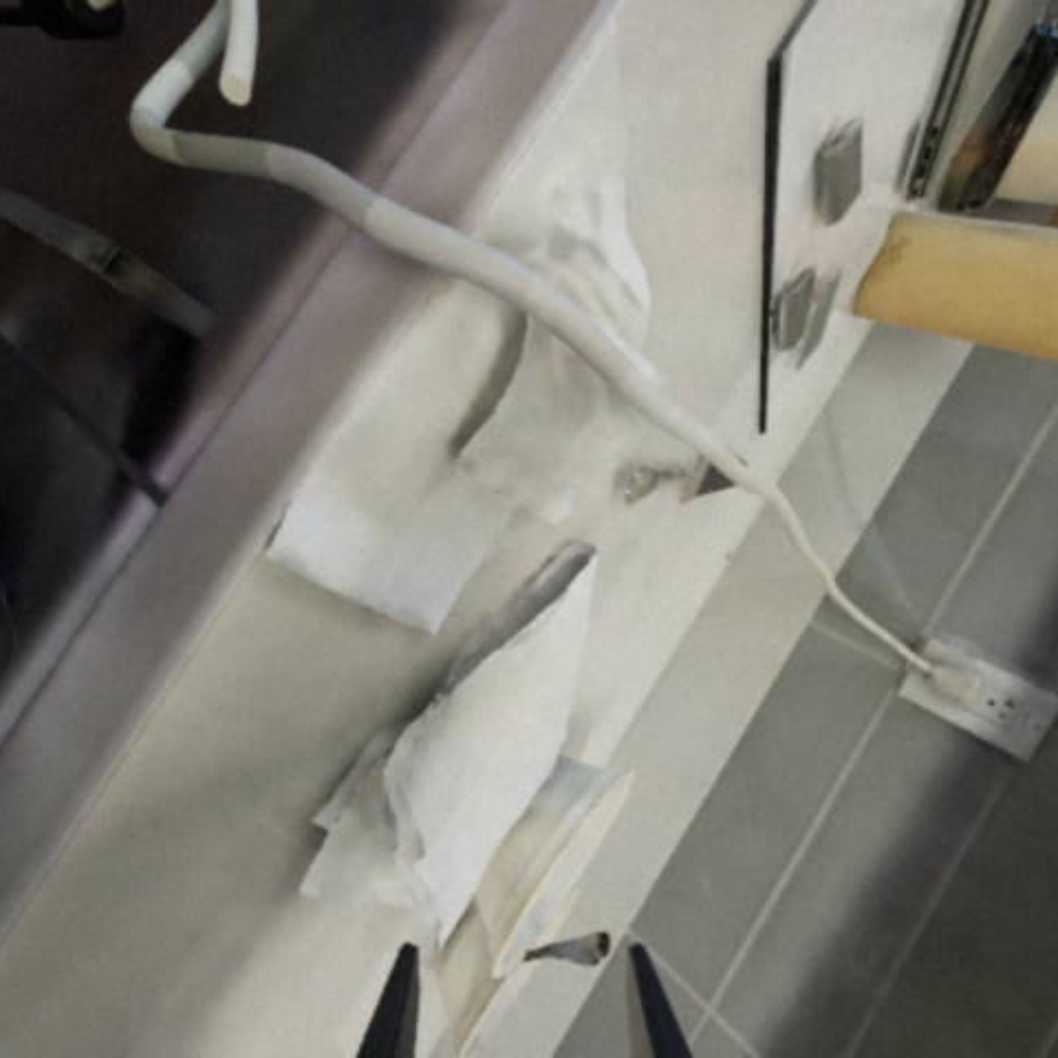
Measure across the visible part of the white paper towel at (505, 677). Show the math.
Real size ≈ 18.0 cm
Edge pixels: (367, 901), (588, 544)
Apparent size = √((588 - 367)² + (901 - 544)²) = 420 px
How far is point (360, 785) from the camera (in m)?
0.186
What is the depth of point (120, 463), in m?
0.170
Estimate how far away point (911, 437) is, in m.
0.599
